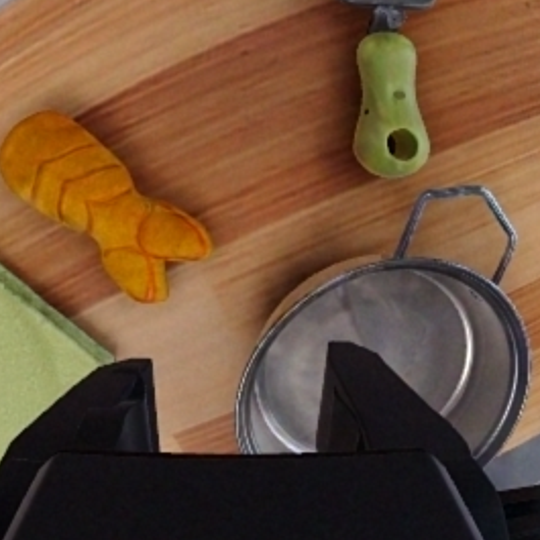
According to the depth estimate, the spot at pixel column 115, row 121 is 5.6 inches from the camera.
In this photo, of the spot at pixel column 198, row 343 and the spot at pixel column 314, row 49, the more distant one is the spot at pixel column 198, row 343.
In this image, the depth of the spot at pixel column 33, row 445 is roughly 2.4 inches.
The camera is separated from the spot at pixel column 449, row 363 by 6.9 inches.
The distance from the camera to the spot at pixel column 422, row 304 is 6.6 inches.
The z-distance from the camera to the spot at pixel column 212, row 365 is 6.7 inches.
